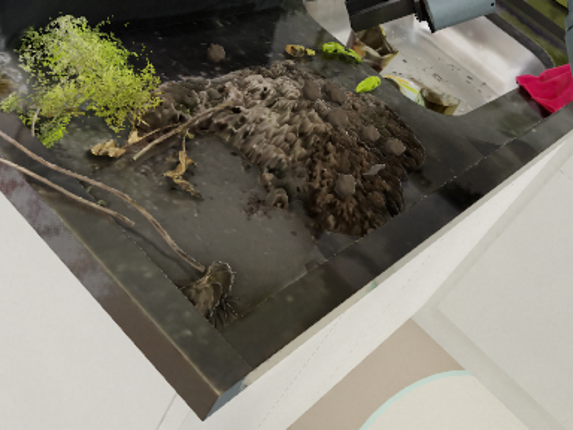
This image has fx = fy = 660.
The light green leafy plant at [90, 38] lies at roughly 27.7 inches from the camera.
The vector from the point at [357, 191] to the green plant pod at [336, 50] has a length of 12.7 inches.
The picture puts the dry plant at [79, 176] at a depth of 21.6 inches.
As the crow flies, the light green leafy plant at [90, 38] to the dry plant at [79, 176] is 8.7 inches.
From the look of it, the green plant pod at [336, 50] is 37.8 inches from the camera.
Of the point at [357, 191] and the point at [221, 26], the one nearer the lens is the point at [357, 191].
